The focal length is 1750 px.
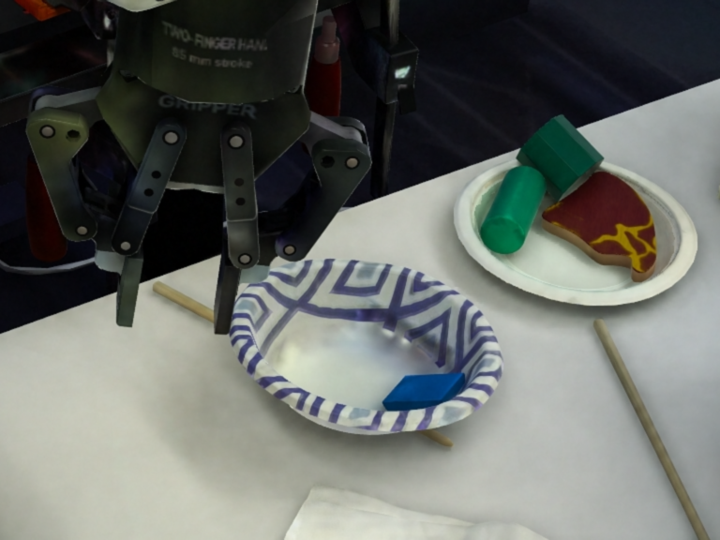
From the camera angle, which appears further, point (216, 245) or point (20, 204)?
point (20, 204)

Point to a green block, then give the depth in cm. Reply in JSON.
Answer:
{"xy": [504, 214], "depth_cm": 106.9}

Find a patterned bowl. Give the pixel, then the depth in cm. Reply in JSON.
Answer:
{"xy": [292, 321], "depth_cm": 100.0}

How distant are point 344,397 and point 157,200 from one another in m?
0.300

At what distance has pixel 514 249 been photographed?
1079 millimetres

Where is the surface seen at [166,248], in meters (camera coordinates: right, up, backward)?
(-0.134, 0.015, -1.208)

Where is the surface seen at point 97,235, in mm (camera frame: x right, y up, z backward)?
(-107, 14, -711)

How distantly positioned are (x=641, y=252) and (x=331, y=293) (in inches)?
7.95

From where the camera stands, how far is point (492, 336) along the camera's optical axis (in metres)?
0.974

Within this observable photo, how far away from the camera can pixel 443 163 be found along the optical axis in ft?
8.076

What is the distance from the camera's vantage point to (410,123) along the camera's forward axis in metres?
2.534

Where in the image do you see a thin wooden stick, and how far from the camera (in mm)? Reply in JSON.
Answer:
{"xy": [194, 307], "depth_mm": 1024}

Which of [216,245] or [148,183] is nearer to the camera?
[148,183]

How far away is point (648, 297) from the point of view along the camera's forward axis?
41.14 inches

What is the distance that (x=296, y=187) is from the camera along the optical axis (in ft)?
7.855

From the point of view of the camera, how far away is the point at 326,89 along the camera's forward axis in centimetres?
116.8

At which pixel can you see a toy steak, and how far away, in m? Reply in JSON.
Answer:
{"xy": [582, 219], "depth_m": 1.102}

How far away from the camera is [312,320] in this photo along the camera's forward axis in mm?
1010

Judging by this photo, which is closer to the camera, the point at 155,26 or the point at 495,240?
the point at 155,26

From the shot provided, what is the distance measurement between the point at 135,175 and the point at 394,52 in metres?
0.398

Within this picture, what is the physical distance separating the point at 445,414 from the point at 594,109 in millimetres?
1738
